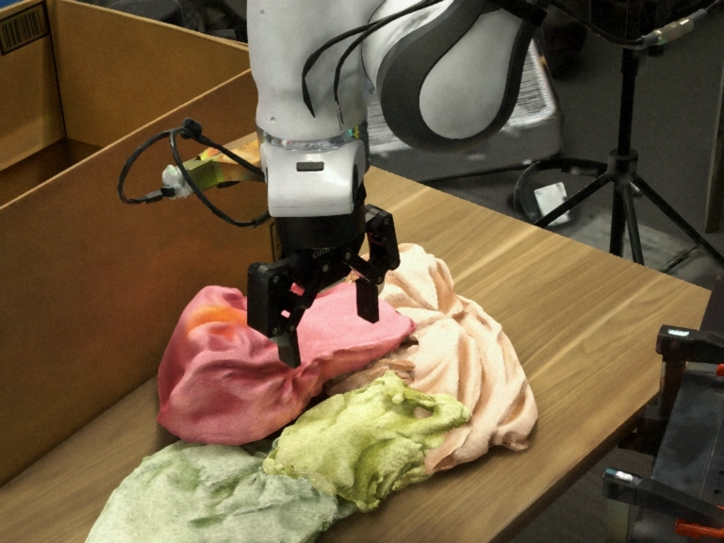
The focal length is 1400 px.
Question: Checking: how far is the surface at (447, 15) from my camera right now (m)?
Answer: 0.97m

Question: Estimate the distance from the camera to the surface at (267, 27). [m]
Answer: 1.03m

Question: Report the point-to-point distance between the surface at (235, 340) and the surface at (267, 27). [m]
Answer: 0.34m

